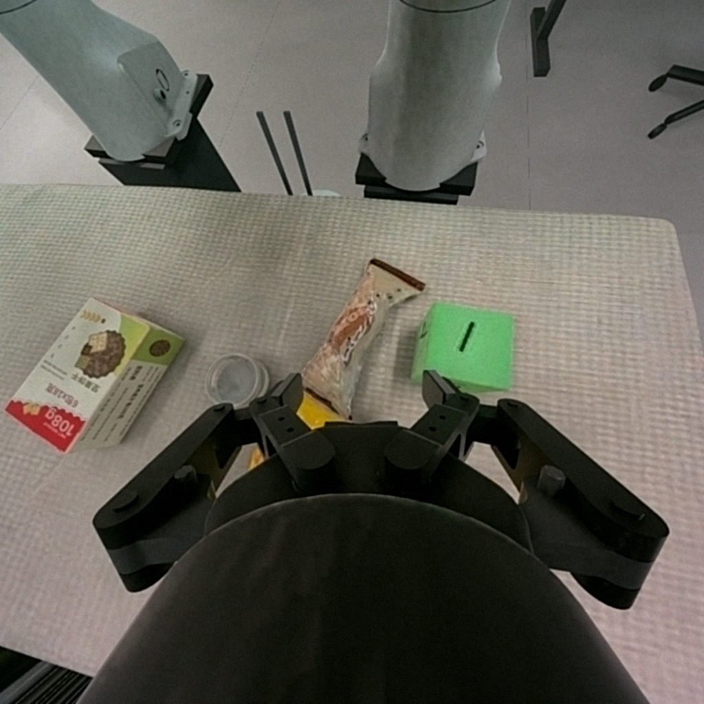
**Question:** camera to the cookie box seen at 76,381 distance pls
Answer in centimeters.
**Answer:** Approximately 23.3 centimeters.

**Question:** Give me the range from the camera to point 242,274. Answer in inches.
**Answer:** Looks like 12.1 inches.

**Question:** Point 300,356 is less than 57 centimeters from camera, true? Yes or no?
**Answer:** Yes.

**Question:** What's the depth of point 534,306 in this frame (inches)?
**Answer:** Depth: 10.3 inches.

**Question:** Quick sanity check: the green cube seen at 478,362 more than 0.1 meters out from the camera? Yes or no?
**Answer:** Yes.

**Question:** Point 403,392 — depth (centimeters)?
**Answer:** Maybe 25.1 centimeters.

